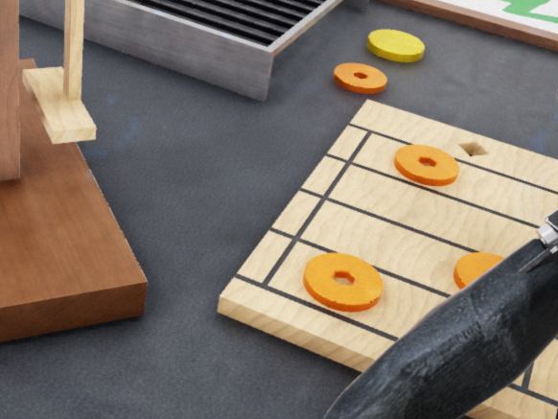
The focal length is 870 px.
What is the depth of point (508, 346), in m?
0.210
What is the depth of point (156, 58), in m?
0.413
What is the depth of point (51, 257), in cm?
26.7
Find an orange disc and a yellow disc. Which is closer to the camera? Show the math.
Orange disc: at (404, 155), depth ≈ 35.2 cm
Yellow disc: at (406, 48), depth ≈ 45.4 cm
Compare the depths: 35.2 < 45.4
Closer: orange disc
